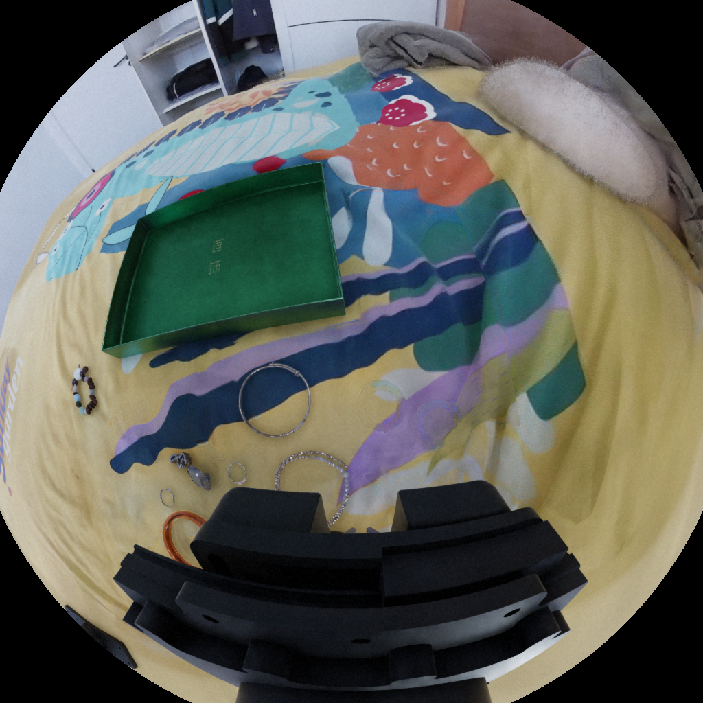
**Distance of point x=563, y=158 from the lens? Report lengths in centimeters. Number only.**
18.8

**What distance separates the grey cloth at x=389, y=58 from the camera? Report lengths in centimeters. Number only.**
34.8

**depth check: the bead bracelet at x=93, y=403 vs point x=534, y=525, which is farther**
bead bracelet at x=93, y=403

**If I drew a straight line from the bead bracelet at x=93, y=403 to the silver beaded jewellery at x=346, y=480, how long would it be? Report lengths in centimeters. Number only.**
33.6

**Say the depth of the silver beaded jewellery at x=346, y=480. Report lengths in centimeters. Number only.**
20.7

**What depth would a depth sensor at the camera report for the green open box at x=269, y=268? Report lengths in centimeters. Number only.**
27.3

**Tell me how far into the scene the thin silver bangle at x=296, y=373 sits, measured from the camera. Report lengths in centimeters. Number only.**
23.4

